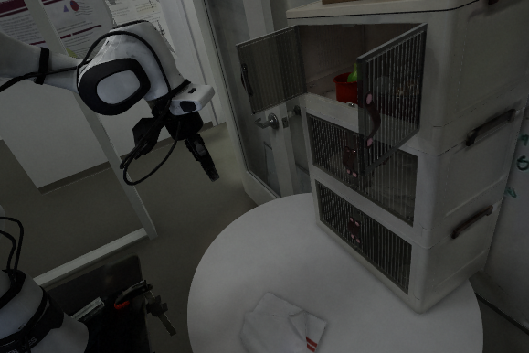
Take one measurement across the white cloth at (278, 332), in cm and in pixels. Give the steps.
Actual size ~ 23.1 cm
Edges: (244, 317), (315, 350)
Apparent size = sqrt((315 - 244)**2 + (350 - 317)**2) = 78 px
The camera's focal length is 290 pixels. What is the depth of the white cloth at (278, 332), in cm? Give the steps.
Distance = focal length * actual size / apparent size = 290 * 23.1 / 78 = 85.9 cm
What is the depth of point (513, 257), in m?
0.829
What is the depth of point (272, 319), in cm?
90.5
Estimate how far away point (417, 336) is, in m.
0.787
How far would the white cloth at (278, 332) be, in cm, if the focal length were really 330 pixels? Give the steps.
Distance = focal length * actual size / apparent size = 330 * 23.1 / 78 = 97.7 cm
